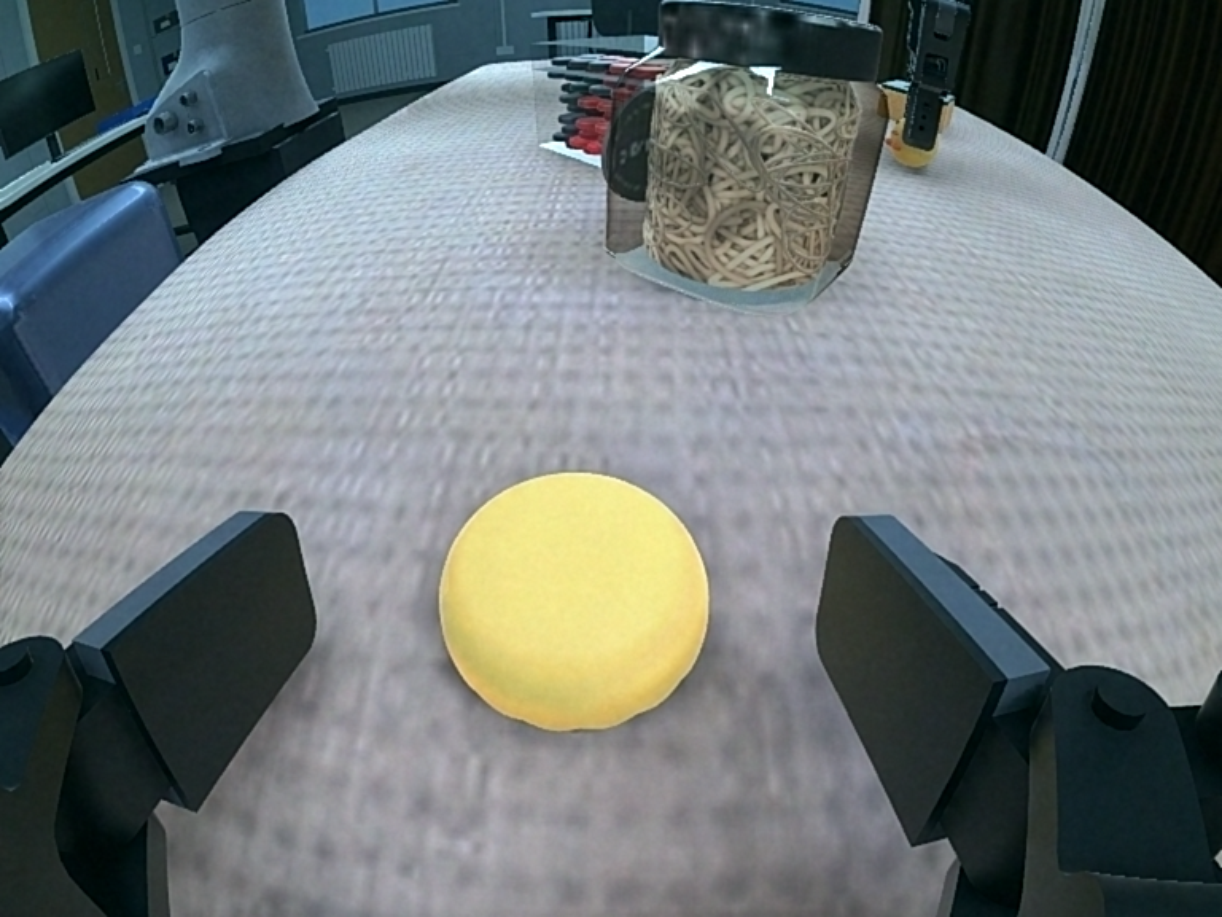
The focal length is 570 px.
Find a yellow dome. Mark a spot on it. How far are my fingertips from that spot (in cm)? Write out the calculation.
Where the fingertips would meet: pixel (554, 577), depth ~ 7.5 cm
Yellow dome: pixel (540, 570), depth ~ 8.4 cm
Forward = object depth - fingertip depth = 8.4 - 7.5 = 0.9 cm
Right of the fingertips ~ -0.3 cm
Down from the fingertips ~ 0.1 cm
Straight-line distance = sqrt(forward**2 + right**2 + down**2) = sqrt(0.9**2 + (-0.3)**2 + 0.1**2) = 1.0 cm
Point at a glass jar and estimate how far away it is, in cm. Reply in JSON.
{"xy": [802, 152], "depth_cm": 12.1}
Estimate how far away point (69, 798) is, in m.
0.027
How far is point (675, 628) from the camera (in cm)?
8.2
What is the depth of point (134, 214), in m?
0.299
